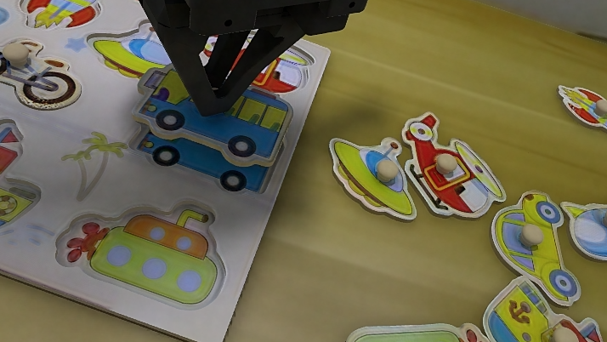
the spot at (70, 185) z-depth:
23.5 centimeters.
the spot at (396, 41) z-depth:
37.1 centimeters.
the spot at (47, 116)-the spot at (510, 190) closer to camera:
The spot at (47, 116).
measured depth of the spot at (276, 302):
22.6 centimeters.
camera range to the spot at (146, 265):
22.2 centimeters.
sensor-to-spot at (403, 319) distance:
23.3 centimeters.
